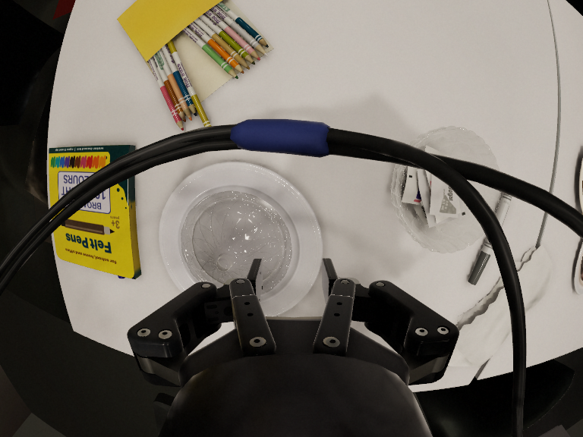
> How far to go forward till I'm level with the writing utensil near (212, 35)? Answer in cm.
~9.3 cm.
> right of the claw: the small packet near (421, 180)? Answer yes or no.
Yes.
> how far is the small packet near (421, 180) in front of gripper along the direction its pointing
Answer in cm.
~7.2 cm.
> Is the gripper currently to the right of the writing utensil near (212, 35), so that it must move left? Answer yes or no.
Yes.
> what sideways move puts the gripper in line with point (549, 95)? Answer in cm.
38.2 cm right.
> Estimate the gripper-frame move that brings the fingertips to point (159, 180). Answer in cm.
15.4 cm left, then 5.9 cm up, then 10.8 cm forward.
